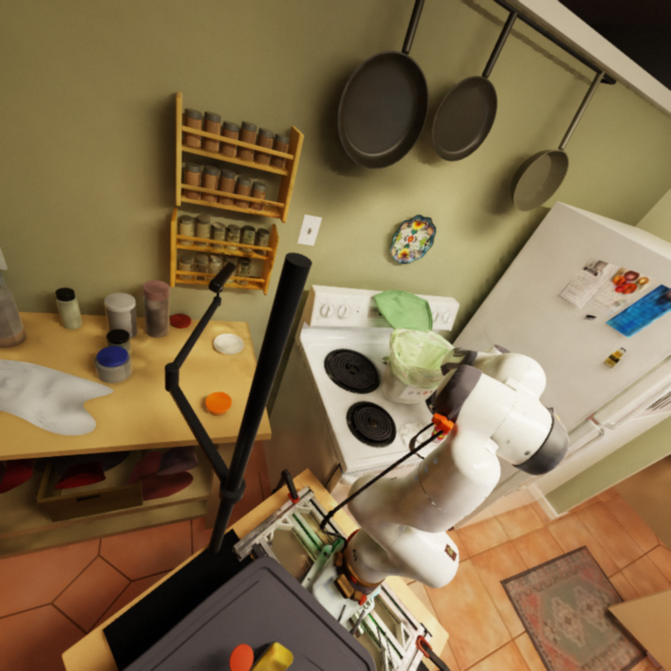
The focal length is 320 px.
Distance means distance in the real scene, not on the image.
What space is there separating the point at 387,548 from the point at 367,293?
36.76 inches

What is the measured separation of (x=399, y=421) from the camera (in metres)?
1.213

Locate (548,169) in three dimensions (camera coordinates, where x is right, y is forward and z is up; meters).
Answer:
(0.843, 1.283, 0.659)

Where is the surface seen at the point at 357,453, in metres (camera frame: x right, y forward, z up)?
(0.072, 1.050, -0.384)

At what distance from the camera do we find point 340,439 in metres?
1.063

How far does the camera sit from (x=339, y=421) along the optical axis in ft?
3.689

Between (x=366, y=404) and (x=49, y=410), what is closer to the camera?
(x=49, y=410)

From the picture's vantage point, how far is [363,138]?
0.982 m

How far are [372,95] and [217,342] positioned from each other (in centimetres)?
93.7

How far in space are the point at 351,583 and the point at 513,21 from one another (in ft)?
4.951

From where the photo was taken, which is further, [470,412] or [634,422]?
[634,422]

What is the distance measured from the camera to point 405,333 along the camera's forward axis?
1261 millimetres

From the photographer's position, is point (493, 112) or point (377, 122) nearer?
point (377, 122)

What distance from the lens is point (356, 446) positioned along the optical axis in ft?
3.505

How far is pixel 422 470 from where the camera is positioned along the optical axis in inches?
22.27

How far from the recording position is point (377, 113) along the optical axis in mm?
946

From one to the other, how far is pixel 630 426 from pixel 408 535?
1.428 meters
